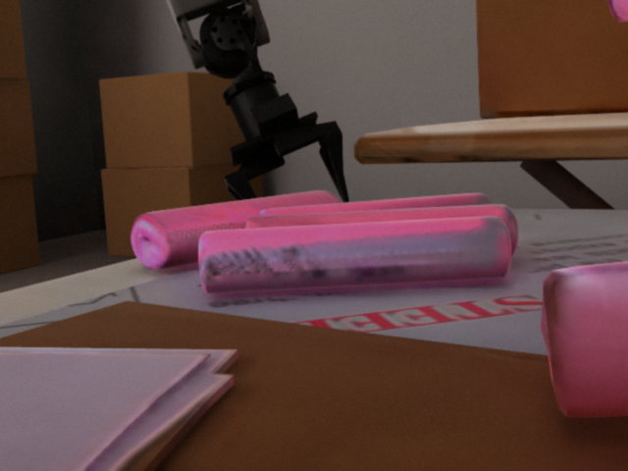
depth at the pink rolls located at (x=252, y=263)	29.5 centimeters.
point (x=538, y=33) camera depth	90.3 centimeters.
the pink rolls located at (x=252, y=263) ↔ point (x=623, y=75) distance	69.5 centimeters.
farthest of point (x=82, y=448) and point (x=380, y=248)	Point (x=380, y=248).
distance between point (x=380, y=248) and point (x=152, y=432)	16.0 centimeters.
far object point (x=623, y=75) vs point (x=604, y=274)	Point (x=623, y=75).
